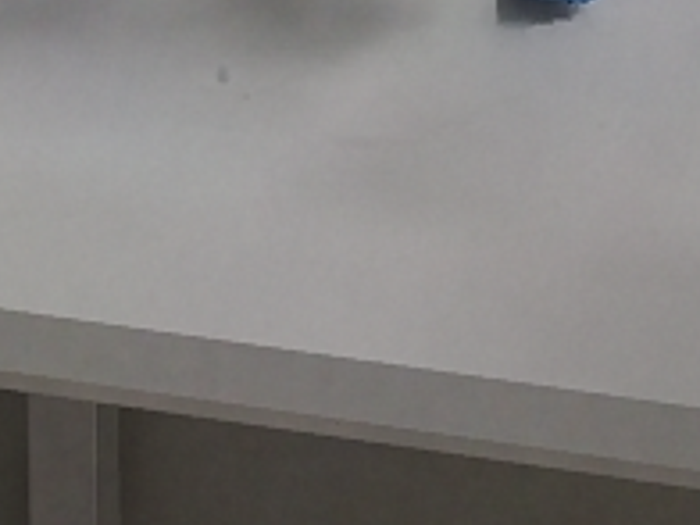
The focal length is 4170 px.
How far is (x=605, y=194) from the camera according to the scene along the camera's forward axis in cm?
152.5

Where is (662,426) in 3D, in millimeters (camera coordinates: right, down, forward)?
(105, 56, 1406)

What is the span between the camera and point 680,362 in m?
1.423

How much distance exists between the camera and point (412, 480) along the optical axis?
2.303m

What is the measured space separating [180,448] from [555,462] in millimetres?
864

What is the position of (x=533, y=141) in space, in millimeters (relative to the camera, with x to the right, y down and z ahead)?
(69, -45, 1560)

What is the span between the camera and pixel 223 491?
2.337 m

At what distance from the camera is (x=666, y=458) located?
1.412 metres

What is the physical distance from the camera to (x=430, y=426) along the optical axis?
4.687 feet

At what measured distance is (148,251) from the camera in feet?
4.868

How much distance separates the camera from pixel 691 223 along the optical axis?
1.508 m

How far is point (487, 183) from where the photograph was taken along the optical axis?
60.27 inches

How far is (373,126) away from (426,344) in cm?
15.9

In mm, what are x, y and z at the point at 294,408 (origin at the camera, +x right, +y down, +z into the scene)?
(-19, 50, 1439)
